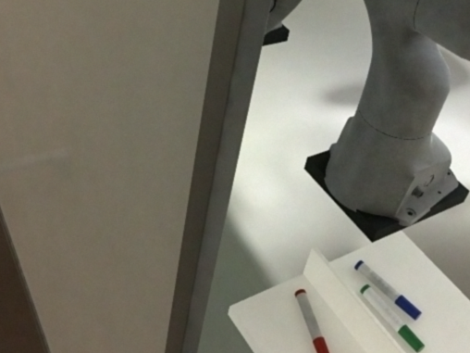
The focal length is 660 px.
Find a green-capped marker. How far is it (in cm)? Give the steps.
Location: (374, 298)
Edge pixels: (362, 286), (400, 326)
Span in pixels = √((400 − 362)² + (326 − 286)²) = 55 px
Real span ≈ 8.6 cm
Distance = focal length × real span ÷ span in pixels = 660 × 8.6 ÷ 55 = 103.2 cm
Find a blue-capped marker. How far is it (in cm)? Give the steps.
Location: (389, 294)
Edge pixels: (356, 263), (397, 298)
Span in pixels = √((397 − 356)² + (298 − 263)²) = 54 px
Real span ≈ 8.6 cm
Distance = focal length × real span ÷ span in pixels = 660 × 8.6 ÷ 54 = 105.1 cm
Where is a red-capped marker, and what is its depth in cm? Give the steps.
Location: (298, 295)
Edge pixels: (298, 289), (316, 337)
Span in pixels = √((316 − 298)² + (337 − 289)²) = 51 px
Real span ≈ 8.4 cm
Distance = focal length × real span ÷ span in pixels = 660 × 8.4 ÷ 51 = 108.7 cm
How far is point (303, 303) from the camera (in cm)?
103.5
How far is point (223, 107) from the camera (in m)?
0.448
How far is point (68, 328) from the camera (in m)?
1.189
